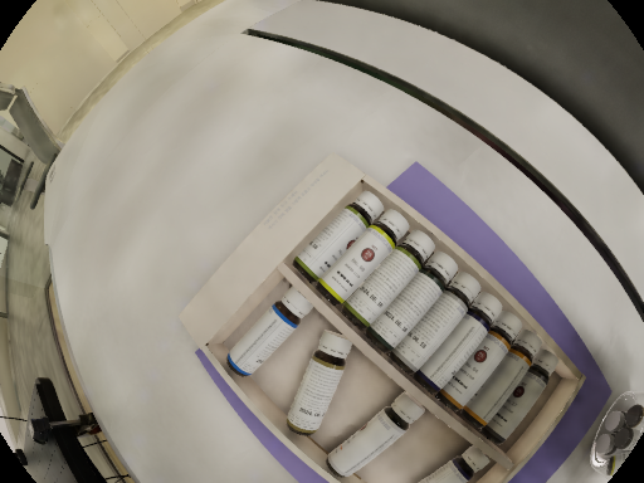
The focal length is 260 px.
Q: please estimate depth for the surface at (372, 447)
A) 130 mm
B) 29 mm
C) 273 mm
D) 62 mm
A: A)
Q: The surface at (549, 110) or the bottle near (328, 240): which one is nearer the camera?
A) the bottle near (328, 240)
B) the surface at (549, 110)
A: A)
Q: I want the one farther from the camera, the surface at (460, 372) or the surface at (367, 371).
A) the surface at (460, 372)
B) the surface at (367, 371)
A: B)
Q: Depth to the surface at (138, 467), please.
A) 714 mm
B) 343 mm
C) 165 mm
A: C)
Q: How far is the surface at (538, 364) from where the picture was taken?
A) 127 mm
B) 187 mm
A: A)
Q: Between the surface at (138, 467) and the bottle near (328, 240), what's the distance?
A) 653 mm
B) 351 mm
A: B)
